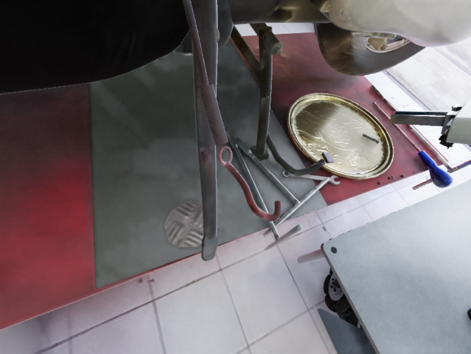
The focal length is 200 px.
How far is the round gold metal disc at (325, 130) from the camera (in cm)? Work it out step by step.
Physical span ≈ 26.8 cm
Edges: (288, 111), (391, 163)
Apparent span = sqrt((391 - 288)^2 + (163 - 111)^2) = 115 px
Depth = focal length * physical span / apparent span = 200 * 26.8 / 115 = 46.6 cm
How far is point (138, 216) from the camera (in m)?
0.335
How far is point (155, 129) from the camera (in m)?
0.427
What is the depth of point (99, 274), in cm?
28.7
